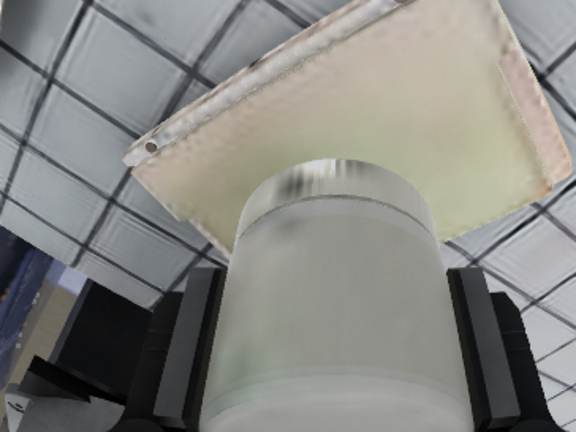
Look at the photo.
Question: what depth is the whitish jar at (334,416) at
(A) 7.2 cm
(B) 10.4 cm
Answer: A

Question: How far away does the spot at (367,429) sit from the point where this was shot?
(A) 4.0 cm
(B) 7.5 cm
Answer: B

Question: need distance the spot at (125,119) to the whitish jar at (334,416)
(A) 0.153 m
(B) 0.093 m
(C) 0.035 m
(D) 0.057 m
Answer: A

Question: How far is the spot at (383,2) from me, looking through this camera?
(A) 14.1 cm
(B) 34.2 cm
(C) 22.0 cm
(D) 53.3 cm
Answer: A

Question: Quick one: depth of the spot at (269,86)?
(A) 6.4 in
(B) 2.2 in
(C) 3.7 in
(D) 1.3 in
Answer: A

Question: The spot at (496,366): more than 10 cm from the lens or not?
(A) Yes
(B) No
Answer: B

